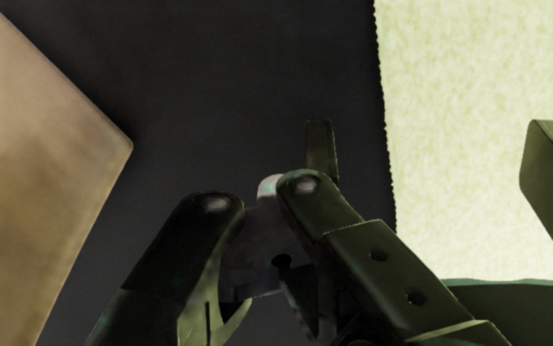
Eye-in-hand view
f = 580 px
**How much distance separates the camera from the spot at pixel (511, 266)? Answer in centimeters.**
Approximately 23 cm.

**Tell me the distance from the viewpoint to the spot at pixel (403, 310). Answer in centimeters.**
Approximately 8 cm.

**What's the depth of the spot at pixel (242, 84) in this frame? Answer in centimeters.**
Approximately 20 cm.

